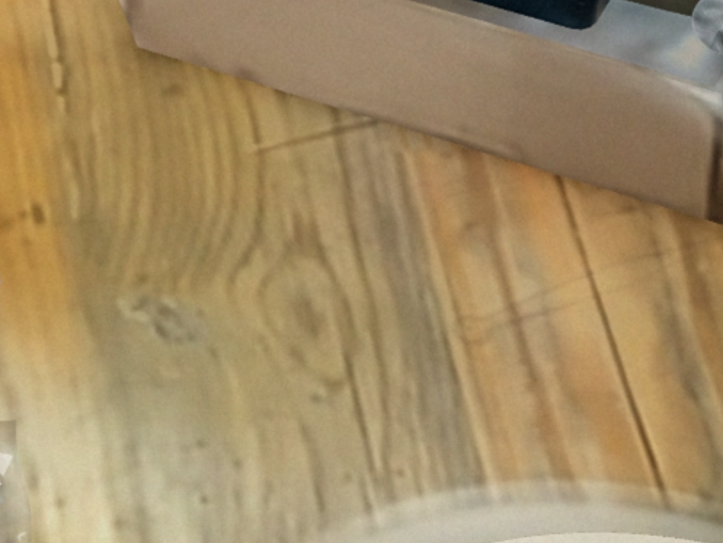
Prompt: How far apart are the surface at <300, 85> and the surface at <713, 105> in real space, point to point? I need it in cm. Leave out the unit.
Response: 13.7

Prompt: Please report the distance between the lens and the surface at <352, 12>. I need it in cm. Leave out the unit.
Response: 109.9

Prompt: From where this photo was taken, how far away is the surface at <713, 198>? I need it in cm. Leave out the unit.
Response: 108.6

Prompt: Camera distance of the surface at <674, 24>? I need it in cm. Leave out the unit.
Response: 116.2

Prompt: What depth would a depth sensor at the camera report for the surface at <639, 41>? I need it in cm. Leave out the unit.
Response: 115.4

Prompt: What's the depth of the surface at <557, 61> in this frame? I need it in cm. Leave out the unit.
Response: 107.5

